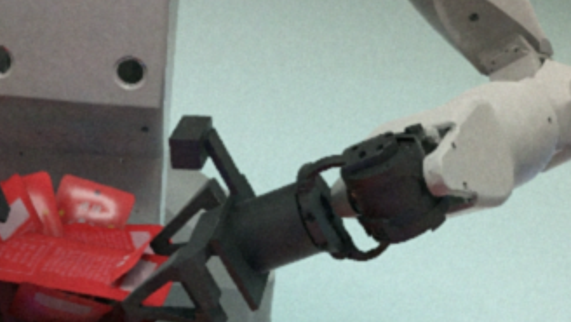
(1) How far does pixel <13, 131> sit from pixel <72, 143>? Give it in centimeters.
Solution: 5.8
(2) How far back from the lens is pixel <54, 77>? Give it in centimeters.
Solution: 91.1
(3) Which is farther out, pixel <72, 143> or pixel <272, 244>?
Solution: pixel <72, 143>
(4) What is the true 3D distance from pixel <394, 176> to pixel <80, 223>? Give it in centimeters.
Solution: 32.3
